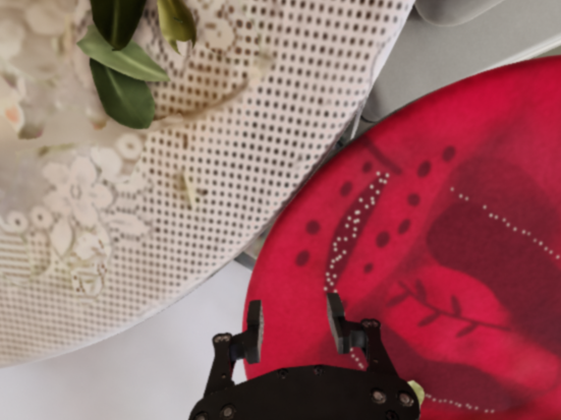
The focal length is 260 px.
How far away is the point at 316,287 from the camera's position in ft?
0.782

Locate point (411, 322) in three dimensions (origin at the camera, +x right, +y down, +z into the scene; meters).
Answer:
(0.127, 0.105, 0.241)

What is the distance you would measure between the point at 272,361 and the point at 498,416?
0.800 ft

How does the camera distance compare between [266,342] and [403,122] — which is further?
[266,342]

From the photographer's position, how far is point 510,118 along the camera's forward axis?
0.585 ft

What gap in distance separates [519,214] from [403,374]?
18.7 centimetres

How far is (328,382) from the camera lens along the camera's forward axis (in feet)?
0.370

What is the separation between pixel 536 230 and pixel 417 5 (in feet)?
1.884

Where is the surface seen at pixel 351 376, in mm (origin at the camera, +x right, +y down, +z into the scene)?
(32, 72, 114)

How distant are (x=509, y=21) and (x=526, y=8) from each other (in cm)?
4.4

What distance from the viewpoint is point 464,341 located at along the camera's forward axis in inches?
9.55

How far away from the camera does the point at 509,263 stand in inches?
8.43

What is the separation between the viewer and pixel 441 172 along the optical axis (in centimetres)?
19.5

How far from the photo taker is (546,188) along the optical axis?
19.1cm

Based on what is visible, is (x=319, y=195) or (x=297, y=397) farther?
(x=319, y=195)

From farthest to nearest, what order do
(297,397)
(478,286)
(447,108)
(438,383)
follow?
(438,383), (478,286), (447,108), (297,397)

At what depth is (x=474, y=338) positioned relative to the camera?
0.789ft
